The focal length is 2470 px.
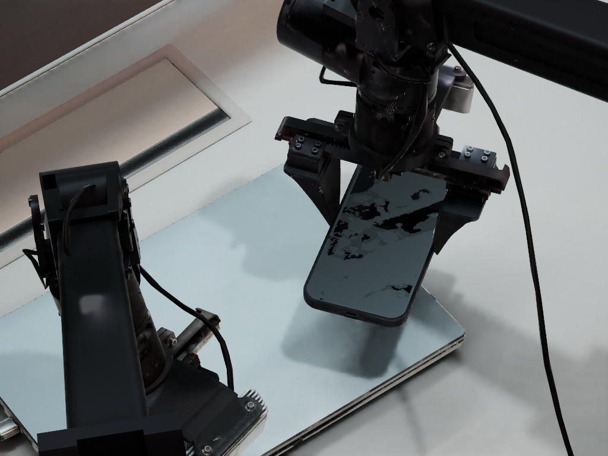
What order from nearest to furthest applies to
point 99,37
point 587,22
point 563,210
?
point 587,22
point 563,210
point 99,37

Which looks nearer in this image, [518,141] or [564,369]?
[564,369]

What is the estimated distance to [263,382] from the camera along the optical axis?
1.87 meters

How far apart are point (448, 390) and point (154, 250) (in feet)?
0.86

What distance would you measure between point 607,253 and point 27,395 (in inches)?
18.75

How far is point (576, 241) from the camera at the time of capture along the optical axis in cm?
198.5

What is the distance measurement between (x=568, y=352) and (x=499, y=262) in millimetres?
103

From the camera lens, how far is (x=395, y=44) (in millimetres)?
1684

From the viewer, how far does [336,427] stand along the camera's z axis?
187.1cm

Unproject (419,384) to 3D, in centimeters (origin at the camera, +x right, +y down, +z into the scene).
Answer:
(8.9, 12.0, 189.6)

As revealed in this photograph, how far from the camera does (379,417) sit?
73.86 inches

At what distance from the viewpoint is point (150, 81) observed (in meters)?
2.11

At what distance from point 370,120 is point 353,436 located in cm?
25.7

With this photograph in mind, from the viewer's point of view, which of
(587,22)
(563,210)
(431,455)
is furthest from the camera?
(563,210)

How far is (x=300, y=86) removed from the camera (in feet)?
6.90

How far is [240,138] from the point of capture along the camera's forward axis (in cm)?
206.5

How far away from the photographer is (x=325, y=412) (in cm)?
185.4

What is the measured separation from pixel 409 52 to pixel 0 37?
45.0cm

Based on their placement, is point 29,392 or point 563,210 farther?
point 563,210

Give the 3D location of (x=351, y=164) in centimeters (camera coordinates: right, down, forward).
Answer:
(3.9, -5.2, 204.3)

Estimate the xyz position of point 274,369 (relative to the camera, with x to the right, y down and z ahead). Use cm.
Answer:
(-2.2, 10.8, 188.0)

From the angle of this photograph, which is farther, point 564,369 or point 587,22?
point 564,369

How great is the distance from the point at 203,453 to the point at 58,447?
246mm
